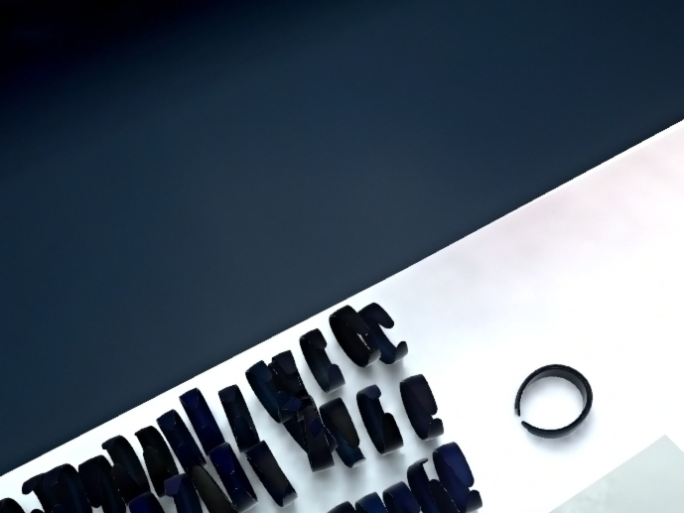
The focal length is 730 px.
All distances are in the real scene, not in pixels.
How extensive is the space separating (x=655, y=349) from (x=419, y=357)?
45.5cm

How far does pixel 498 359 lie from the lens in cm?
145.5

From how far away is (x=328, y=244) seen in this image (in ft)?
8.20

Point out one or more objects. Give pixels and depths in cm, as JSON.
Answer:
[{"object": "black headband", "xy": [537, 433], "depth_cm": 134.9}]

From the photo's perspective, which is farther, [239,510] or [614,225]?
[614,225]

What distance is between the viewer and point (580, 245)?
1589 millimetres

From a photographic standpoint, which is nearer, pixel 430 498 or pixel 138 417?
pixel 430 498

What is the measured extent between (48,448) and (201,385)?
0.98m

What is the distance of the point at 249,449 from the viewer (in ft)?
4.23

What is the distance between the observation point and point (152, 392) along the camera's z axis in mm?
2233

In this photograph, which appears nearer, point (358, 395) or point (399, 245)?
point (358, 395)

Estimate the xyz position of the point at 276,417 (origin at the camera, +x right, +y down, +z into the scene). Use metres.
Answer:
(-0.126, 0.307, 1.394)

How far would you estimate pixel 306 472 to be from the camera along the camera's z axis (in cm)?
134.9

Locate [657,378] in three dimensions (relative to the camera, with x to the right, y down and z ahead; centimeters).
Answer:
(59.7, 23.1, 142.4)

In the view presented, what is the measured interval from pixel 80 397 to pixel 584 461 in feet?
5.02

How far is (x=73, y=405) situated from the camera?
87.34 inches

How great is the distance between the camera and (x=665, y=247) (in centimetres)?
157.8

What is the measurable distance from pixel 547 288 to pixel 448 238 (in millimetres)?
968
